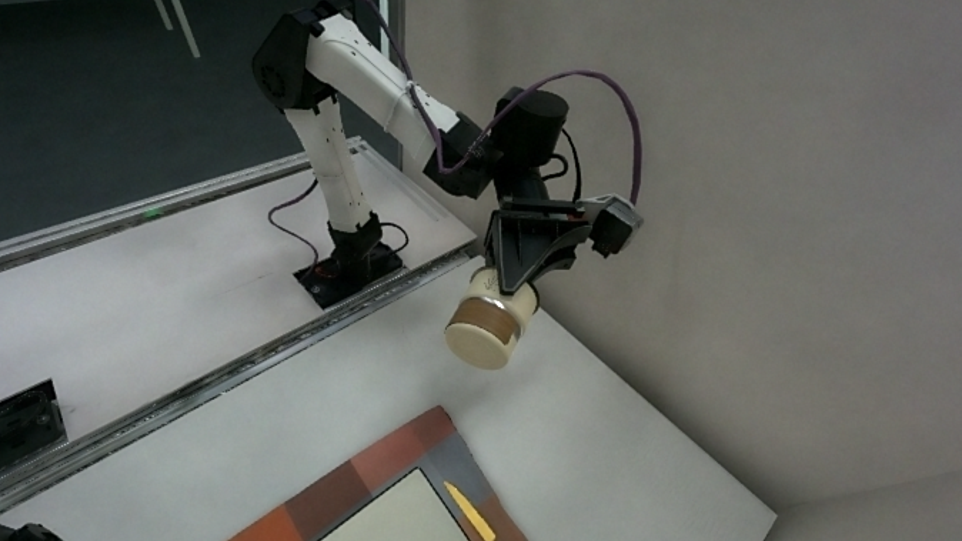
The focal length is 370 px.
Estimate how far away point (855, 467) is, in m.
0.50
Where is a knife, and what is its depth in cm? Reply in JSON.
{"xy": [450, 487], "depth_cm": 56.5}
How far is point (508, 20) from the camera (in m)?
0.57
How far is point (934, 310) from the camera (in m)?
0.37
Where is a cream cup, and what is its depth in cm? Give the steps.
Location: (493, 326)
Endpoints: (459, 302), (523, 334)
Span in pixels = √((523 - 459)² + (334 - 302)²) = 72 px
Actual span ≈ 7.0 cm
Depth = focal length · actual span / span in pixels = 370 · 7.0 / 72 = 36.0 cm
